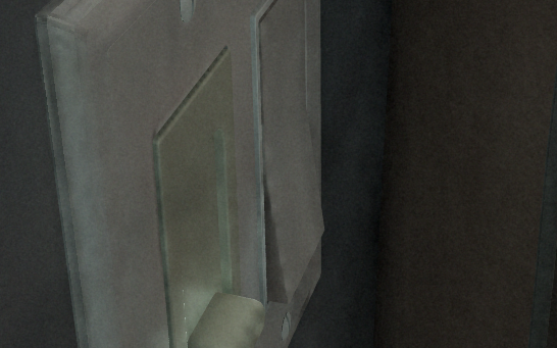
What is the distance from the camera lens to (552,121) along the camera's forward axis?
0.882ft

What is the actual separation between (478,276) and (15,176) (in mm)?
186

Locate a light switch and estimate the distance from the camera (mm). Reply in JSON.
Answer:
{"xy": [289, 217], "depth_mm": 249}

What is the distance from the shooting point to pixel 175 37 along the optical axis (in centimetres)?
18.2

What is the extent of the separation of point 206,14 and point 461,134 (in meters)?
0.13

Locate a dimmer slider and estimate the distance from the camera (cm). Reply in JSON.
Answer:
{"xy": [224, 342], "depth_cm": 20.9}

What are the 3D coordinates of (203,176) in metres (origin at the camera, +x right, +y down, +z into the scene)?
(-0.013, 0.000, 0.206)

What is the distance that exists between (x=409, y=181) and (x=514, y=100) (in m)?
0.06

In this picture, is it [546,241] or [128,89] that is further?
[546,241]

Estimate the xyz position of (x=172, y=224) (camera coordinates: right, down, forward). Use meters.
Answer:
(-0.016, 0.008, 0.189)

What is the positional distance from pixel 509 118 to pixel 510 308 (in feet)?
0.17

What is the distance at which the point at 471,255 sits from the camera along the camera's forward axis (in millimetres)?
316

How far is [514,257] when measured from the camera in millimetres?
298

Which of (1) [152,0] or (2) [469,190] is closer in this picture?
(1) [152,0]

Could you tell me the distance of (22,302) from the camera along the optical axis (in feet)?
0.52

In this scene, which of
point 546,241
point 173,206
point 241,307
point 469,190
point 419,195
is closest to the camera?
point 173,206

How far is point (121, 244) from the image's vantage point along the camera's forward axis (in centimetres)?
17.2

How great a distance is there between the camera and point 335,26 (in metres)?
0.30

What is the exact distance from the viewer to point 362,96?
0.35m
